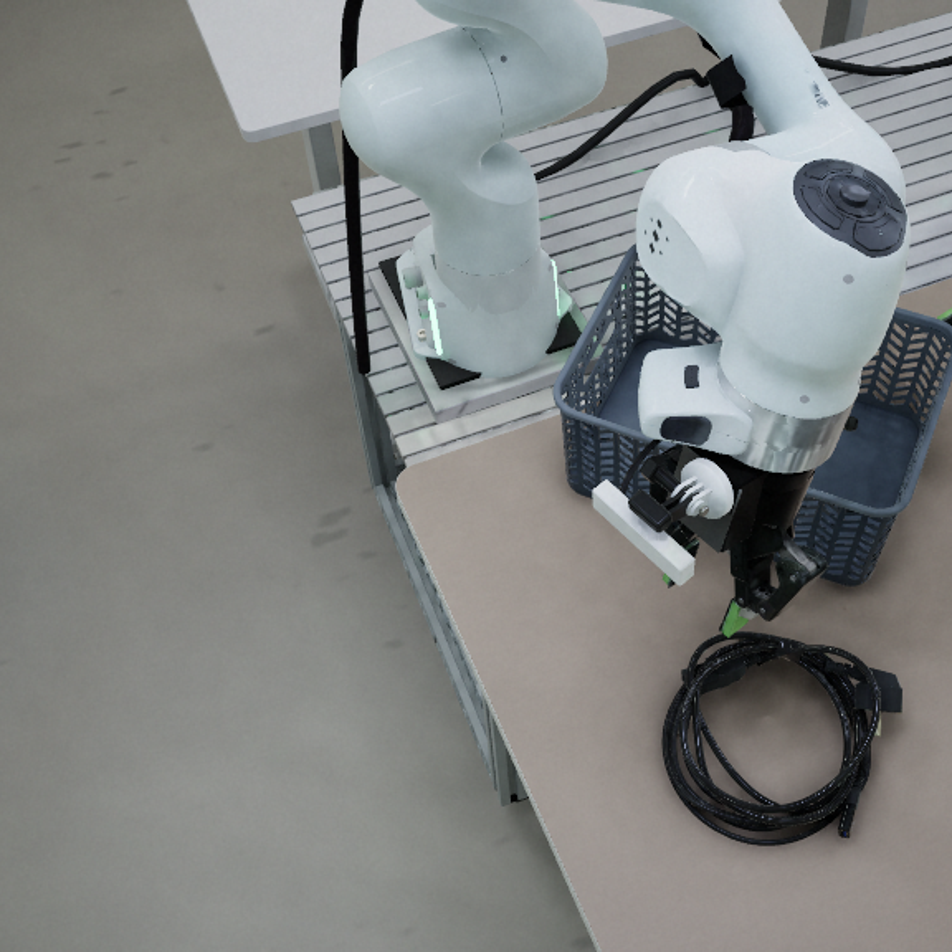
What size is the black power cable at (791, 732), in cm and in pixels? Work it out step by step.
True span ~ 14.4 cm
Edges: (681, 711), (867, 748)
Span in pixels = sqrt((867 - 681)**2 + (748 - 711)**2) = 190 px
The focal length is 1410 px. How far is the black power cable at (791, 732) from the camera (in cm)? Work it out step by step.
Depth = focal length * true span / span in pixels = 1410 * 14.4 / 190 = 106.9 cm
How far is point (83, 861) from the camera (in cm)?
201.5
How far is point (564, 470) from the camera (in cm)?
129.6
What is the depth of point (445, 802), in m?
2.06
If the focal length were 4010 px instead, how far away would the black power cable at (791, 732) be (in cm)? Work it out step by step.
Depth = focal length * true span / span in pixels = 4010 * 14.4 / 190 = 303.9 cm
